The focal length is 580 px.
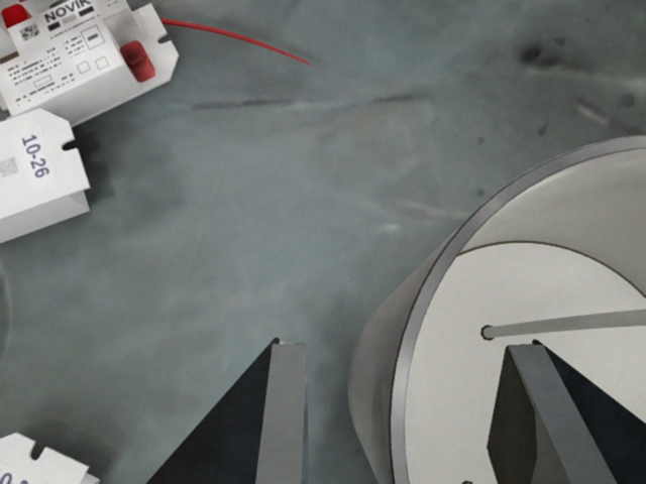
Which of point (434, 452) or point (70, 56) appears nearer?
point (434, 452)

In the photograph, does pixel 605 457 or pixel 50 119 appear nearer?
pixel 605 457

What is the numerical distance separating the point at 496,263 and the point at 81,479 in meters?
0.175

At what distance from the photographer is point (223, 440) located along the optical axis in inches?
3.26

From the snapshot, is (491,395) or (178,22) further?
(178,22)

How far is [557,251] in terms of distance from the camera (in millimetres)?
183

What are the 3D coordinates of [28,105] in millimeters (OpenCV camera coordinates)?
(-129, -60, 254)

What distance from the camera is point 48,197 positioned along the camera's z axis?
0.807 ft

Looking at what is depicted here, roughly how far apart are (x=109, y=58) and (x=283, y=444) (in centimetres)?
22.7

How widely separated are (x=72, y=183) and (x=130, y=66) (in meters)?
0.063

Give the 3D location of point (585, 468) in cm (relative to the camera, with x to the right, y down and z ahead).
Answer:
(3.5, 3.1, 7.8)

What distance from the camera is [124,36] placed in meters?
0.280

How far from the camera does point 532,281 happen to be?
181 mm

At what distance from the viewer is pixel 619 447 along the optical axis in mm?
82

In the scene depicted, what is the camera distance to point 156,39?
289 millimetres

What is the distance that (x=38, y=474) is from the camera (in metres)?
0.224
